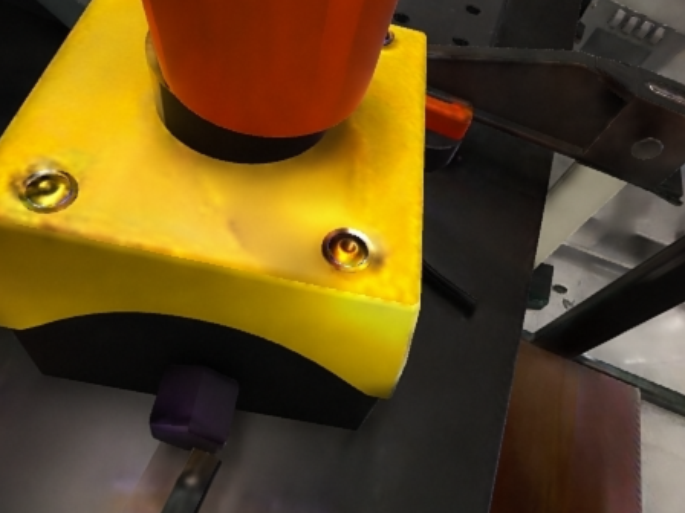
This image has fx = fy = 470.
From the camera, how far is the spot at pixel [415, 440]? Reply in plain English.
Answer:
The camera sees the spot at pixel [415, 440] at a depth of 4.6 inches.
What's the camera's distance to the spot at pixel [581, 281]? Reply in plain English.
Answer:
By my estimate, the spot at pixel [581, 281] is 43.0 inches from the camera.
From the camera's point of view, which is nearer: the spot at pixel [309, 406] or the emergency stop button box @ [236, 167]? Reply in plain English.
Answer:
In this photo, of the spot at pixel [309, 406] and the emergency stop button box @ [236, 167], the one closer to the camera is the emergency stop button box @ [236, 167].
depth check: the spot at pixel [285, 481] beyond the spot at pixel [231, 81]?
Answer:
yes
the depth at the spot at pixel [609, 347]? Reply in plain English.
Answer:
In this image, the depth of the spot at pixel [609, 347] is roughly 39.9 inches.
